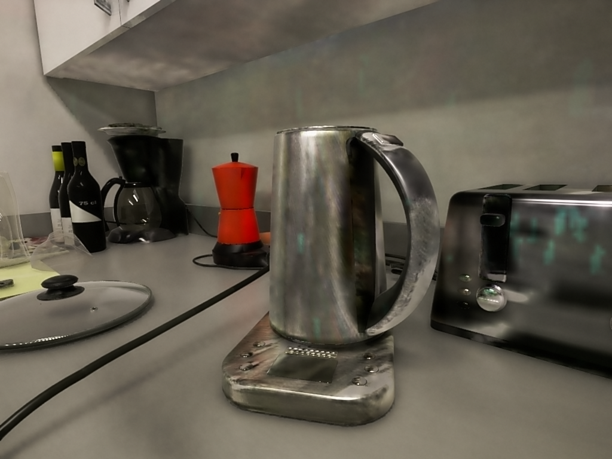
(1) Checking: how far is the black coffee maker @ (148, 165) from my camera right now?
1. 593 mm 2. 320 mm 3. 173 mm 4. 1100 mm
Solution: 4
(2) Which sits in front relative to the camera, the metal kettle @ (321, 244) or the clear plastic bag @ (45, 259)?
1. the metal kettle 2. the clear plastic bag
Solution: 1
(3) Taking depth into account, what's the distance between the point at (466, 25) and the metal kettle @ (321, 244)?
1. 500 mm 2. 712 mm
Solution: 1
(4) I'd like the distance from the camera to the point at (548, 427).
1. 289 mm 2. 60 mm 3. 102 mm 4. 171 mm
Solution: 1
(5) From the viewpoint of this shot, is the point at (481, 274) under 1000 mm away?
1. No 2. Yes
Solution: 2
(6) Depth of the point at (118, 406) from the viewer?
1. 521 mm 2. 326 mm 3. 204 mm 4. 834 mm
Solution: 2
